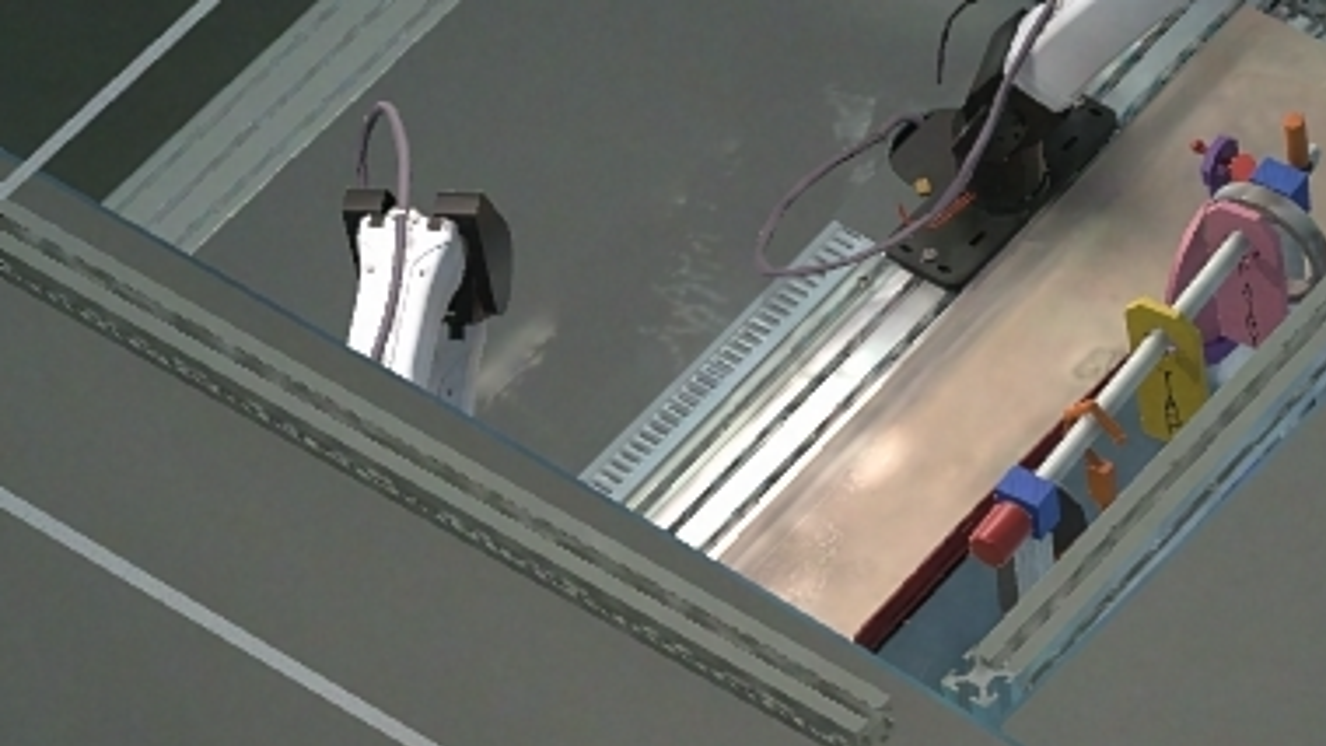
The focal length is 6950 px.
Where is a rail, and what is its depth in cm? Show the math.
Position in the image: (995, 527)
Edge pixels: (979, 560), (1023, 508)
Size in the image = sqrt((1023 - 979)^2 + (560 - 508)^2) = 68 px
Real size: about 4.3 cm
Distance from the camera = focal length * real size / size in the image = 6950 * 4.3 / 68 = 439.5 cm
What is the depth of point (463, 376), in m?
4.595
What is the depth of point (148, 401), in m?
3.939
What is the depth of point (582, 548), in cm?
364.0
